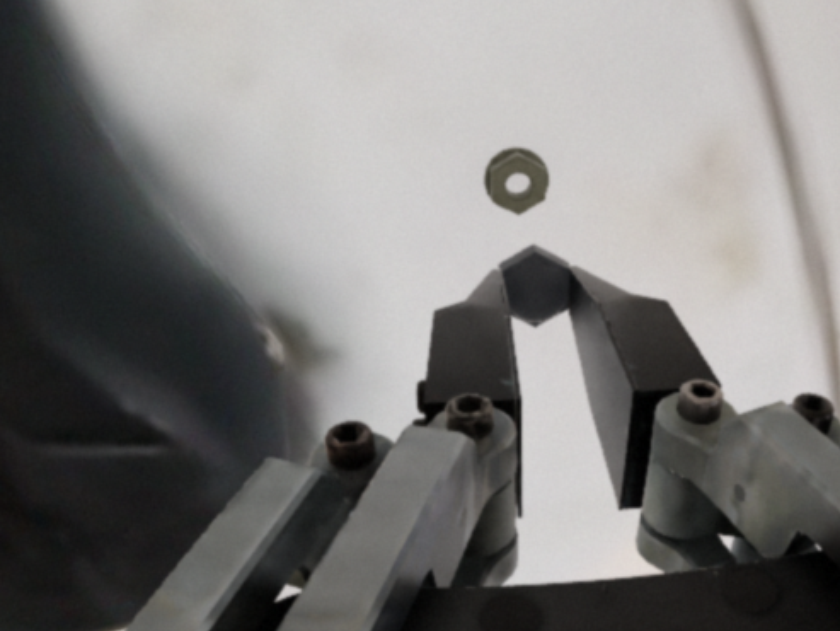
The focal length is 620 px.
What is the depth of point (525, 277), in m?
0.123
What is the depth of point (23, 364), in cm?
12.1
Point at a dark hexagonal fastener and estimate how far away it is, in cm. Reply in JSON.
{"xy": [534, 285], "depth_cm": 12.3}
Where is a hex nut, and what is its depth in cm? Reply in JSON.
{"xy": [503, 169], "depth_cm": 15.4}
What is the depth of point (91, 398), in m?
0.133
